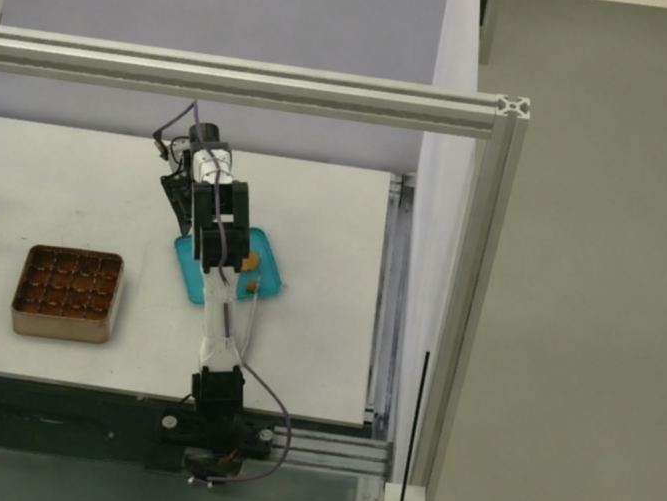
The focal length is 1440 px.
> What is the depth value of the brown box at pixel (68, 325) (meters)?
2.64 m
> How far away does the spot at (30, 293) sit from the point where this was shot (meters)?
2.72 m
> Distance of the spot at (339, 433) from the lens (meters)?
2.59 m
> What depth would a depth sensor at the camera report for the spot at (297, 365) (meters)?
2.68 m
> So how far away from us is the spot at (335, 149) in this picture (meters)?
3.09 m
